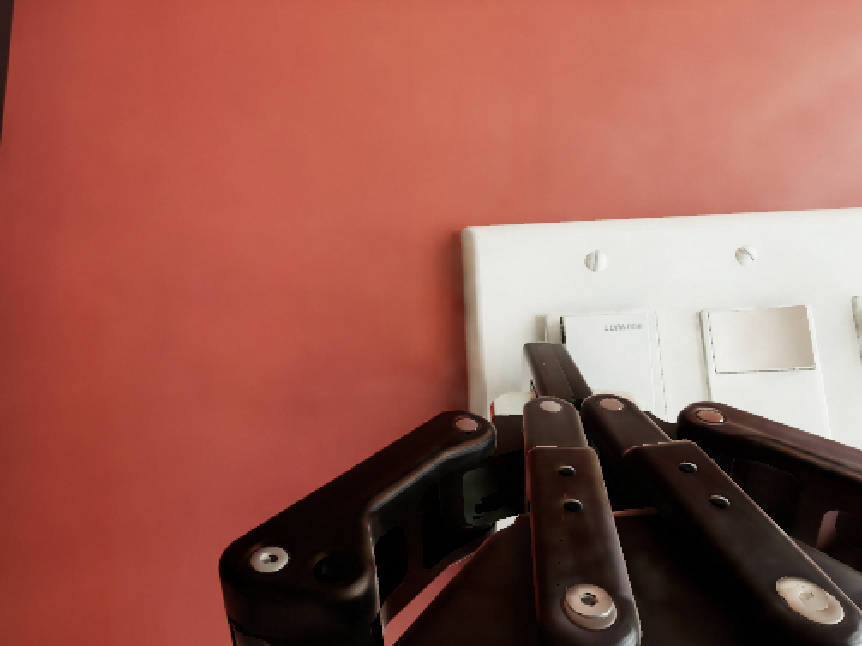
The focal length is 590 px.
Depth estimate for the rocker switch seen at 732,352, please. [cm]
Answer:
17.5 centimetres, roughly.
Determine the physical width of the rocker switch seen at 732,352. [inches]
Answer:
Probably around 0.7 inches.
